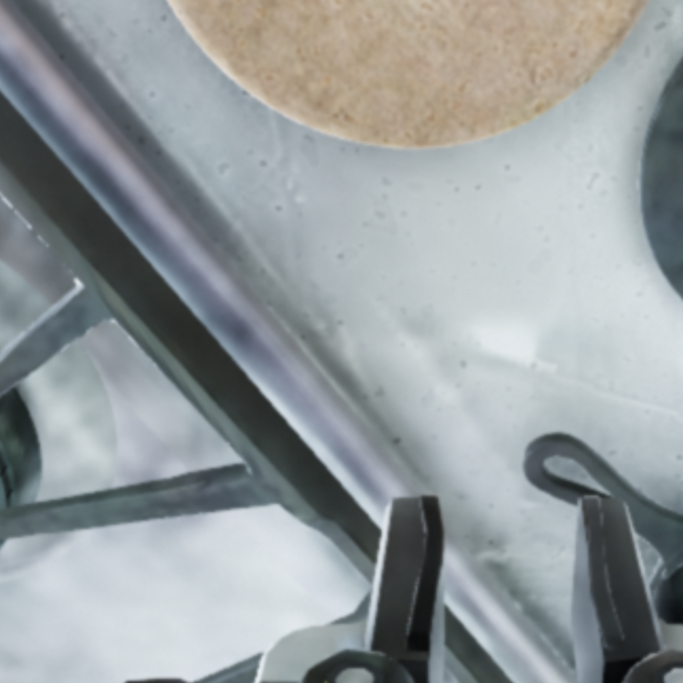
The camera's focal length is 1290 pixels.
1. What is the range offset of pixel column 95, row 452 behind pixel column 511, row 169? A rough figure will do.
4 inches
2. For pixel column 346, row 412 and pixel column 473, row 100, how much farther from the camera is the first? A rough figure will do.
3 inches
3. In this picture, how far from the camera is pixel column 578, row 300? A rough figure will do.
14 inches
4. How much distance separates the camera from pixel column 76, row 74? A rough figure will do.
13 inches
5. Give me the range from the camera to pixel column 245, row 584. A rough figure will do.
19 inches
